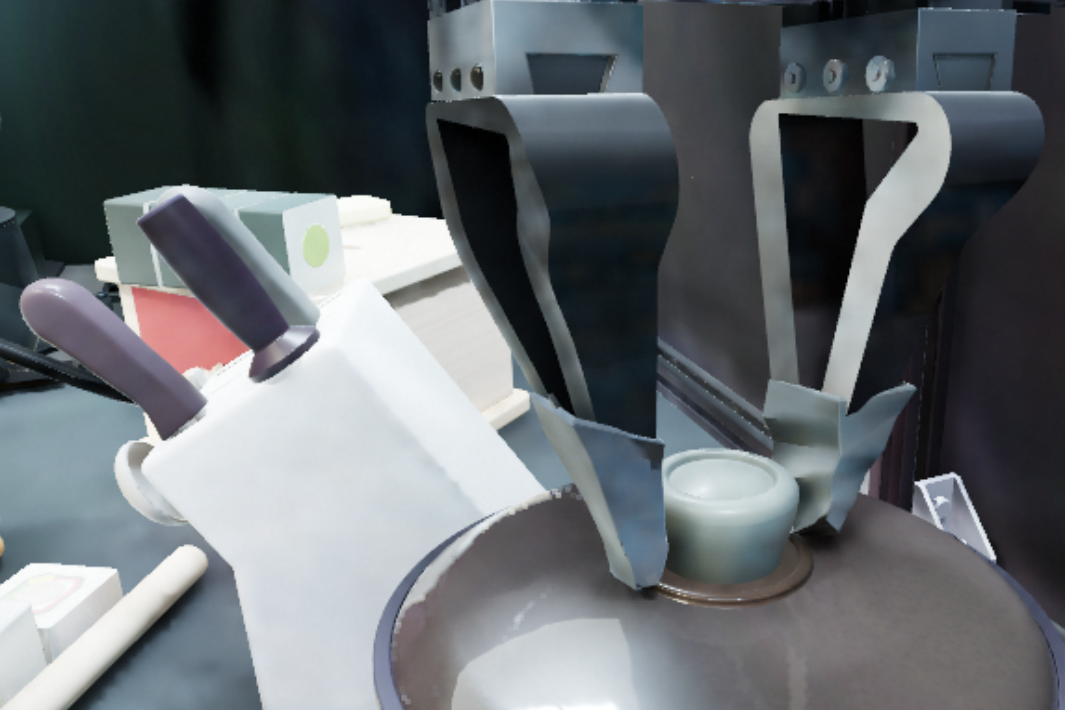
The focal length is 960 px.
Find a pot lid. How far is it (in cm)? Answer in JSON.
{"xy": [920, 709], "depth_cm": 13.3}
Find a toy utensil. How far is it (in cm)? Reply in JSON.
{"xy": [171, 223], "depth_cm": 24.9}
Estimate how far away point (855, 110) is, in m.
0.154
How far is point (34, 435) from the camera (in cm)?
53.3
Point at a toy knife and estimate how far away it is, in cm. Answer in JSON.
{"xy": [58, 322], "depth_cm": 25.6}
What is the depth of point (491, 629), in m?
0.148
